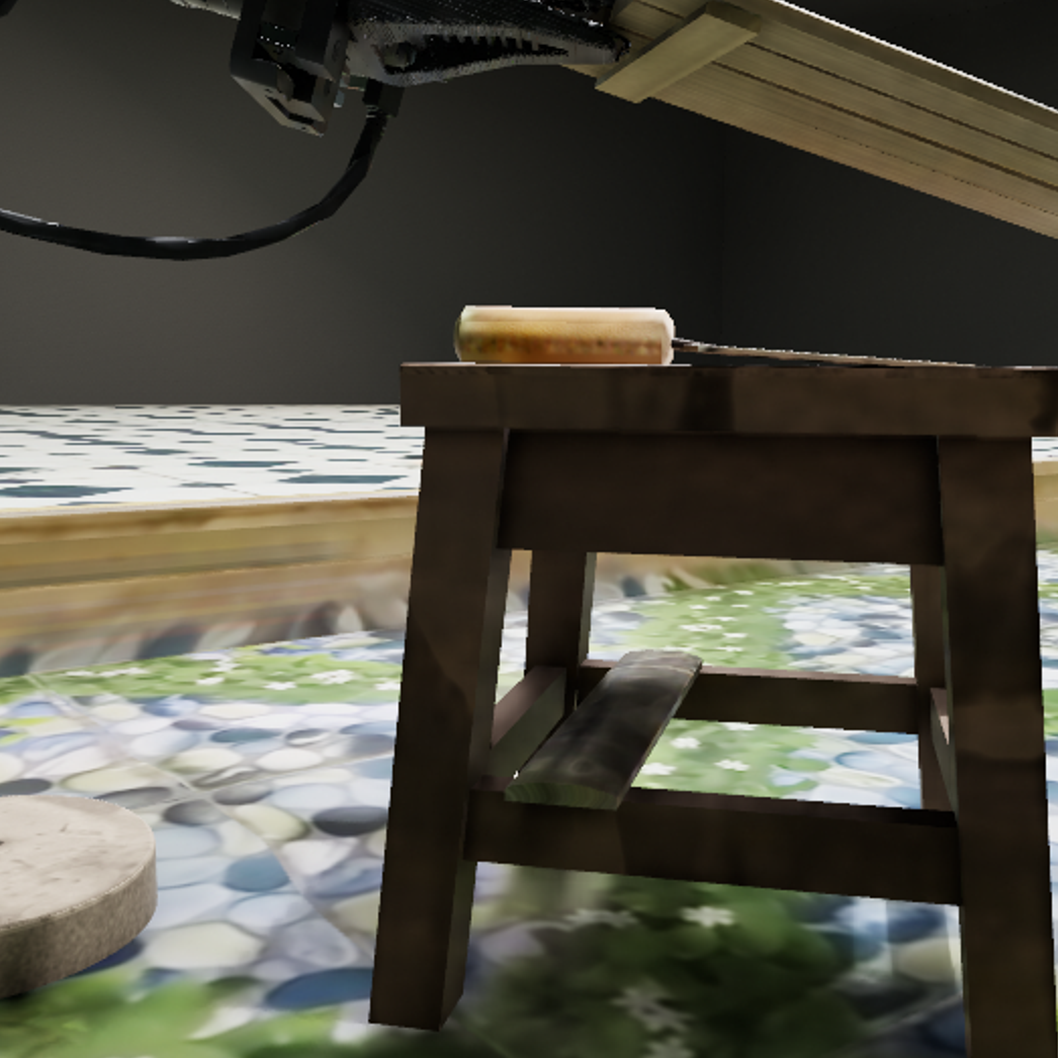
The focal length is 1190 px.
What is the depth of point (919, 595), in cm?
63.4
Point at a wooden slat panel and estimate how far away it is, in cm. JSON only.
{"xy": [739, 27], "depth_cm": 31.3}
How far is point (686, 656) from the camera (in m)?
0.680
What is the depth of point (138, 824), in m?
0.610
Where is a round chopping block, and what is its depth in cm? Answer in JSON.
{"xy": [69, 880], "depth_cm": 54.0}
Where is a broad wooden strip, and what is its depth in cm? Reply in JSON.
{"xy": [607, 755], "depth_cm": 49.3}
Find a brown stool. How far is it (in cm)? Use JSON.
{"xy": [702, 490], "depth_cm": 45.2}
